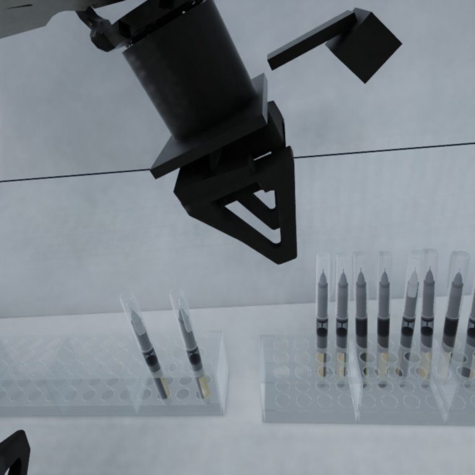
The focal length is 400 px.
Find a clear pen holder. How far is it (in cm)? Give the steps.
Position in the image: (453, 396)
Edge pixels: (366, 348), (366, 424)
Size in the image = 424 - 348 = 76 px
Real size ≈ 6.4 cm
Distance = focal length · real size / size in the image = 400 · 6.4 / 76 = 33.7 cm
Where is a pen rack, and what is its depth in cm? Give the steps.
Position in the image: (80, 397)
Edge pixels: (113, 333), (114, 416)
Size in the image = √((114 - 113)² + (416 - 333)²) = 83 px
Real size ≈ 7.4 cm
Distance = focal length · real size / size in the image = 400 · 7.4 / 83 = 35.7 cm
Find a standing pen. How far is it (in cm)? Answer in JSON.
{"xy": [323, 293], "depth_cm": 31.4}
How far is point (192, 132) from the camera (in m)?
0.220
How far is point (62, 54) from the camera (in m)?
0.323
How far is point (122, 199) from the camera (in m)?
0.397
